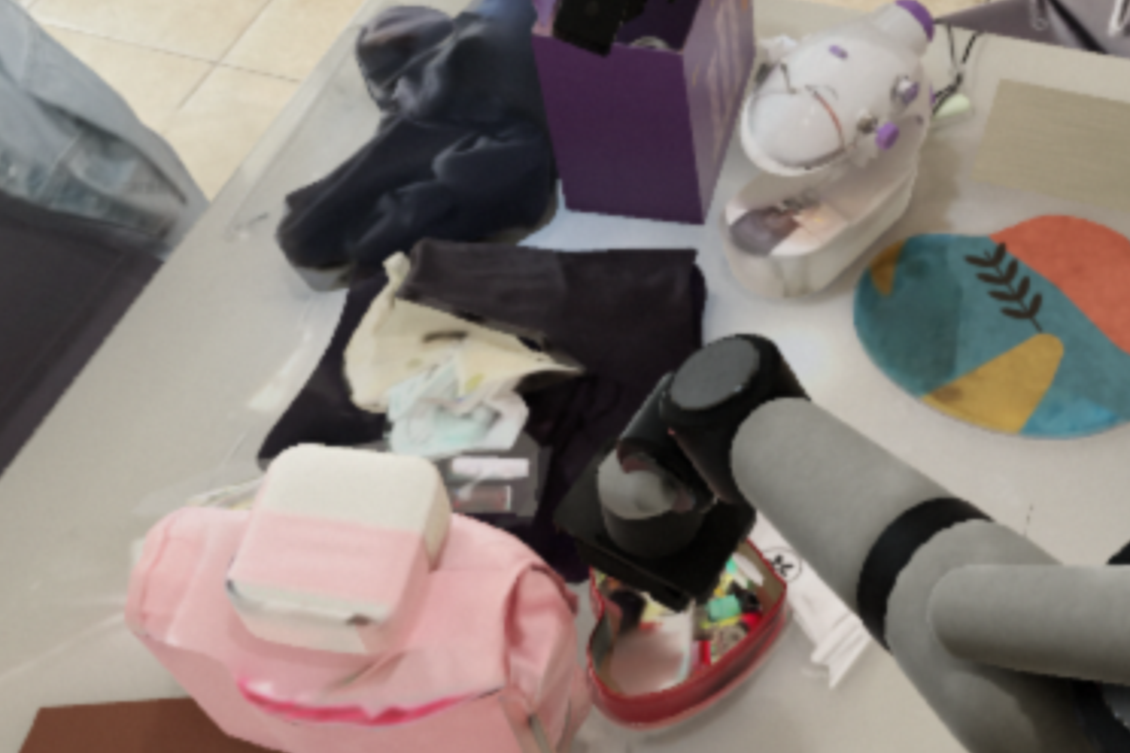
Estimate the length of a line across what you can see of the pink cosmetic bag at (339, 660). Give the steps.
Actual size ≈ 23.2 cm
Opposite edges: (155, 656), (579, 666)
Apparent size = √((579 - 155)² + (666 - 656)²) = 424 px
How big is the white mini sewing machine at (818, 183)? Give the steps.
Actual size ≈ 22.1 cm
Opposite edges: (790, 297), (861, 15)
Apparent size = √((861 - 790)² + (297 - 15)²) = 291 px
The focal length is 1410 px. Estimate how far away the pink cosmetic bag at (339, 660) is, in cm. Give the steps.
Depth = focal length · actual size / apparent size = 1410 · 23.2 / 424 = 77.2 cm
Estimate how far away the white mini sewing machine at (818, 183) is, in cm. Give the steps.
Depth = focal length · actual size / apparent size = 1410 · 22.1 / 291 = 107.1 cm
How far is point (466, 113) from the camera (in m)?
1.119
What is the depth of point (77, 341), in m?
1.230
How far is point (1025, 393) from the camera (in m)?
1.021
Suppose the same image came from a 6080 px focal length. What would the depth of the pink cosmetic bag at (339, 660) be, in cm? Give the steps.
Depth = focal length · actual size / apparent size = 6080 · 23.2 / 424 = 332.7 cm
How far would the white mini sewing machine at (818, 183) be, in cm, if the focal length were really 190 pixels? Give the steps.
Depth = focal length · actual size / apparent size = 190 · 22.1 / 291 = 14.4 cm
